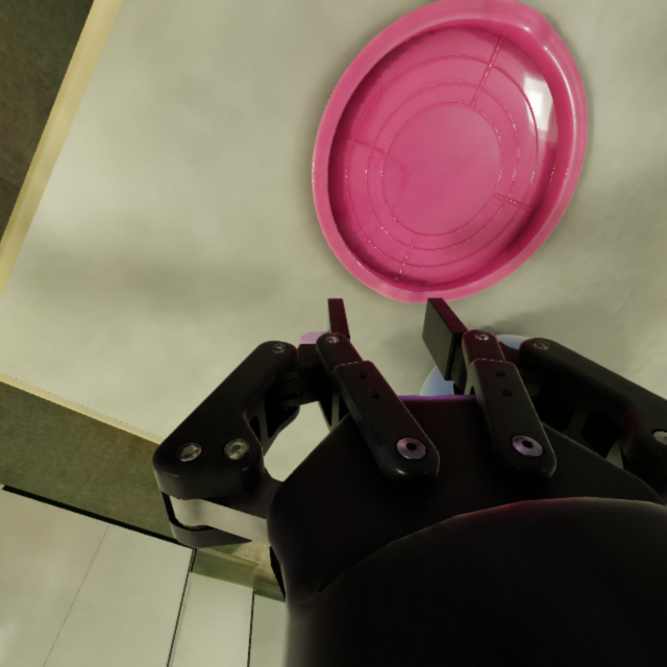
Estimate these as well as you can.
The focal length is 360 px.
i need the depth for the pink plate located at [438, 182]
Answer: 24.8 cm
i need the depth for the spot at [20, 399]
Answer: 117.5 cm
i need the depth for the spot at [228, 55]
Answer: 20.6 cm
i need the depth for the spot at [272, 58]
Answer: 20.8 cm
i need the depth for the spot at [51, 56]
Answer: 77.3 cm
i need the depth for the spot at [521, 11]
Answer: 19.1 cm
